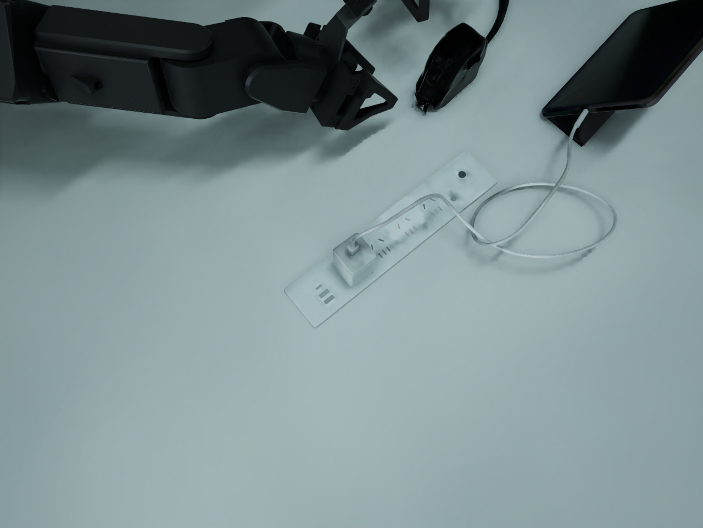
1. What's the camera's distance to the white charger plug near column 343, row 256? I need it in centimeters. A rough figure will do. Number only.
54
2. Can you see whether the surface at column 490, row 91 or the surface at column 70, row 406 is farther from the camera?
surface at column 490, row 91
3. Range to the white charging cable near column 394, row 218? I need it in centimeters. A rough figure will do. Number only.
49
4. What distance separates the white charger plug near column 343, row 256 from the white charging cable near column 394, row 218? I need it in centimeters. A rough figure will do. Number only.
8
